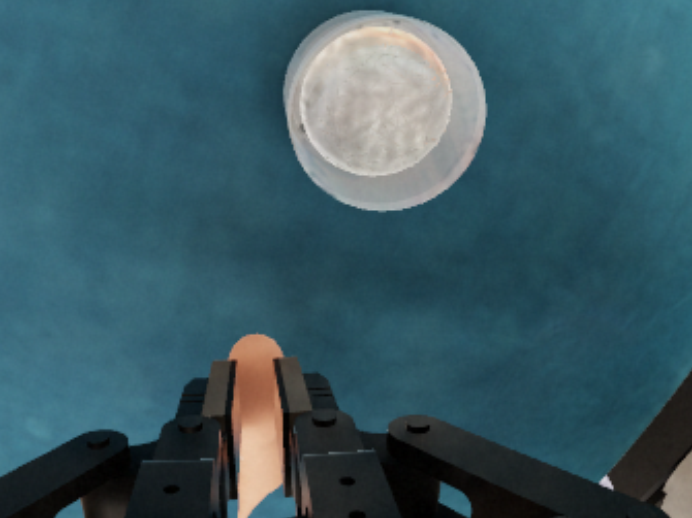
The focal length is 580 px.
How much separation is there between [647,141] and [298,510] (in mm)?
210

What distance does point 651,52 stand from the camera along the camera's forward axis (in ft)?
0.681

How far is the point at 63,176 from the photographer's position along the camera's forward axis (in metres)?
0.192

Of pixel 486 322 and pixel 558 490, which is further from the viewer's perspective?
pixel 486 322

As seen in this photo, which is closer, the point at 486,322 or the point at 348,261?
the point at 348,261

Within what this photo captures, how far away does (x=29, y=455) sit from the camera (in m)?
0.257

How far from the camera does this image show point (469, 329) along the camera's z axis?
10.20 inches

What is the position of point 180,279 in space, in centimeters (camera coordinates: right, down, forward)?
(-6.5, 0.8, 22.2)

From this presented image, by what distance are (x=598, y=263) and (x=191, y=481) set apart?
0.226m

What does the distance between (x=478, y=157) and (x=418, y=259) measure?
48 mm

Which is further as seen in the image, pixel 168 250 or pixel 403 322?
pixel 403 322

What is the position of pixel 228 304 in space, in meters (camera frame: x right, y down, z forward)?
(-0.048, 0.019, 0.231)

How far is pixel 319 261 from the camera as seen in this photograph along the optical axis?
22.9 centimetres

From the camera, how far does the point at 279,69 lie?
0.189 metres

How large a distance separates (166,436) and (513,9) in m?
0.180

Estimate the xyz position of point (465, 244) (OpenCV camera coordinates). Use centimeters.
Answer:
(5.0, -0.6, 23.6)

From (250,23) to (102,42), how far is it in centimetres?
5.1

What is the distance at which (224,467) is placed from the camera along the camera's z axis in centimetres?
11.1

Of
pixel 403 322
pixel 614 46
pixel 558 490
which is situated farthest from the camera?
pixel 403 322

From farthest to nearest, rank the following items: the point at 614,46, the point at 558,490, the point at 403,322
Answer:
the point at 403,322 → the point at 614,46 → the point at 558,490

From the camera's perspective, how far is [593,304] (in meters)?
0.266

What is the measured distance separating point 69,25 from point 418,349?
0.196m

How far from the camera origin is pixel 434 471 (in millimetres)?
100
